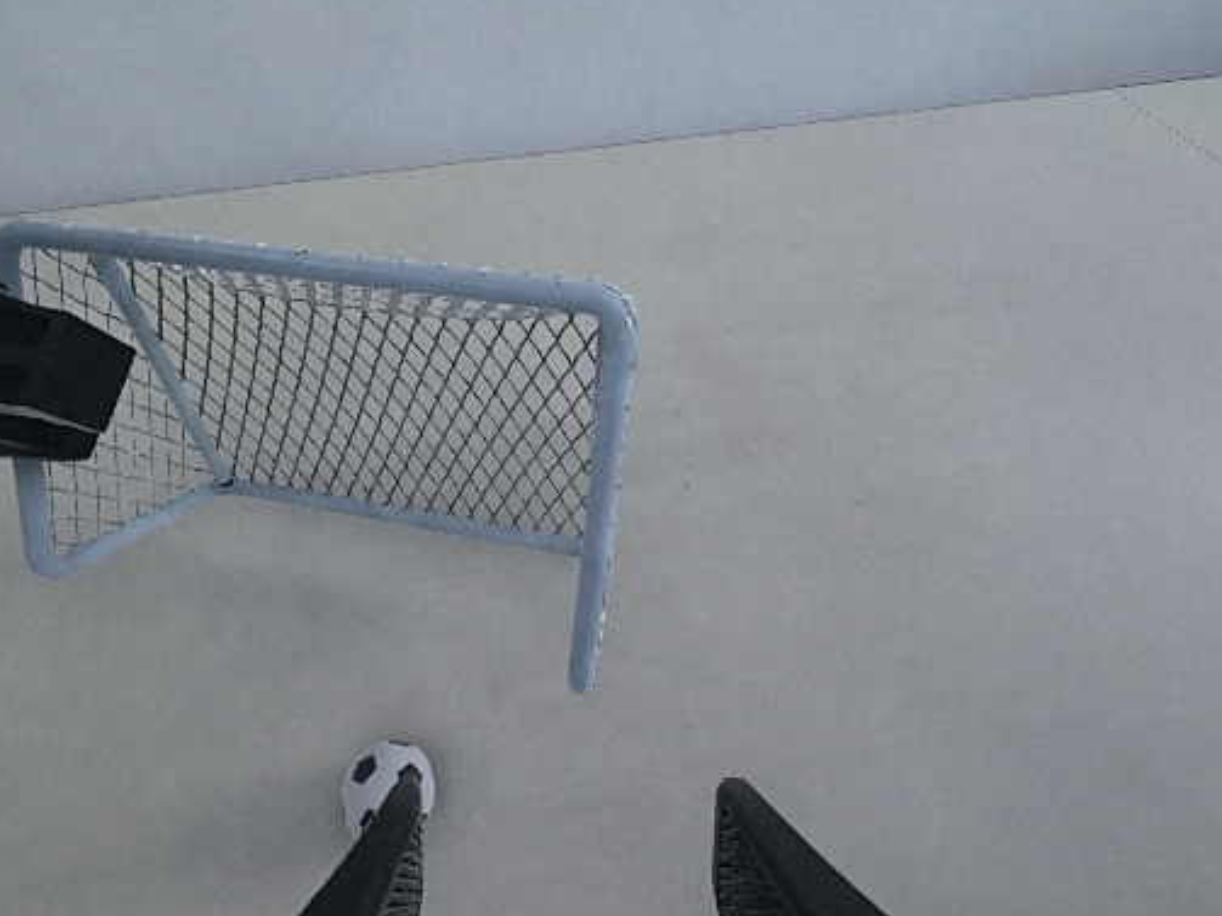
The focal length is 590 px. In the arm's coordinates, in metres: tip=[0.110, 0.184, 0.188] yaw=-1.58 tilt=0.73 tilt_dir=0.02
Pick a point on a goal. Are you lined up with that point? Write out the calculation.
Goal: pixel (37, 535)
Spot straight below the gripper: (556, 840)
Error right in the image ≈ -0.174 m
Error up in the image ≈ 0.082 m
Image right, in the arm's axes = (cos(yaw), sin(yaw)) = (cos(-1.58), sin(-1.58)) = (-0.009, -1.000)
Image up, in the arm's axes = (-sin(yaw), cos(yaw)) = (1.000, -0.009)
Move = error right * image right + error up * image up = -0.174 * (-0.009, -1.000) + 0.082 * (1.000, -0.009) = (0.084, 0.173) m
Target = tip + move = (0.110, 0.184) + (0.084, 0.173) = (0.194, 0.357) m
Length of the move = sqrt(0.084^2 + 0.173^2) = 0.192 m
Lined up (within 0.02 m)? 0.192 >= 0.02, so no
